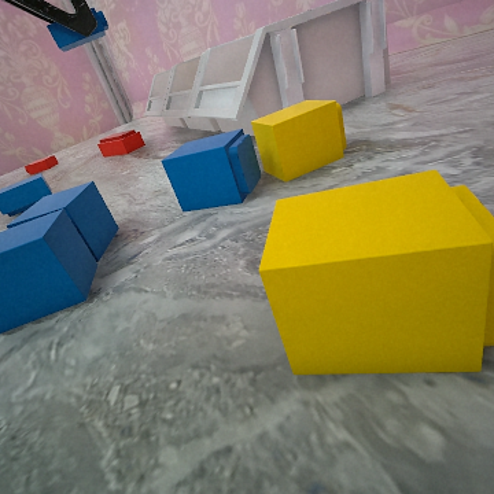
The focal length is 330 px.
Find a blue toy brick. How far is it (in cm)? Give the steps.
Pixel: (232, 162)
Endpoints: (170, 183), (257, 161)
Span in pixels = √((257 - 170)² + (183 - 161)²) = 90 px
True span ≈ 5.1 cm
Distance from the camera = focal length · true span / span in pixels = 330 · 5.1 / 90 = 18.7 cm
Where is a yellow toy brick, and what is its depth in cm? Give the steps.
Pixel: (295, 140)
Endpoints: (260, 154), (342, 122)
Span in pixels = √((342 - 260)² + (154 - 122)²) = 88 px
True span ≈ 5.0 cm
Distance from the camera = focal length · true span / span in pixels = 330 · 5.0 / 88 = 18.8 cm
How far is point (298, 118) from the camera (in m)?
0.174
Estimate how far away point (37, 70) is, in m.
0.801
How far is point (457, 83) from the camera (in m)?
0.257
